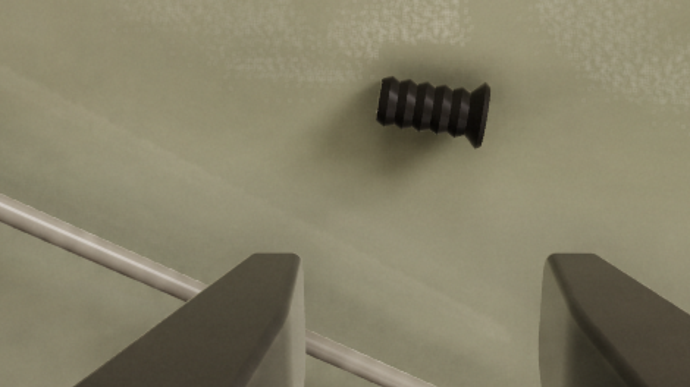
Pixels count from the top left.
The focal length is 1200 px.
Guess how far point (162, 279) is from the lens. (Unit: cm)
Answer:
12.0 cm
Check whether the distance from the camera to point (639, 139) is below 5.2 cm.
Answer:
No
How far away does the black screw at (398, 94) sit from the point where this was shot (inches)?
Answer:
4.3 in
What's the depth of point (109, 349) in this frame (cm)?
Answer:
14.3 cm
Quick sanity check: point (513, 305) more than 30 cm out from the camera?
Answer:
No
